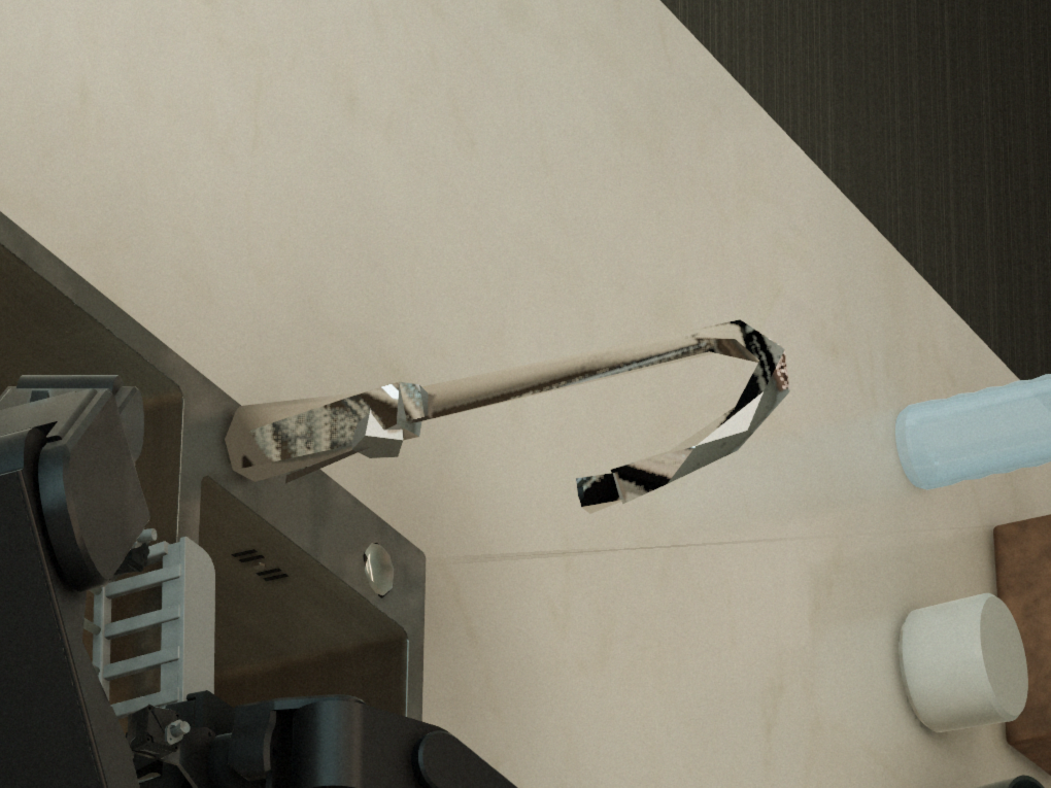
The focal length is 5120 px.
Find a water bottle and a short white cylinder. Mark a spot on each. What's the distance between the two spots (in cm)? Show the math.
Water bottle: at (993, 421), depth ≈ 461.6 cm
Short white cylinder: at (947, 679), depth ≈ 452.7 cm
Difference in the image plane ≈ 23.3 cm
Depth difference = 461.6 - 452.7 = 8.9 cm
Distance = √(difference in the image plane² + depth difference²) = √(23.3² + 8.9²) = 24.9 cm
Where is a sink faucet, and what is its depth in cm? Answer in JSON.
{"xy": [372, 423], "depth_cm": 347.8}
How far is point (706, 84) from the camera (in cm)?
444.1
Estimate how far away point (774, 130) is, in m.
4.559
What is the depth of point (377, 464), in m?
3.733
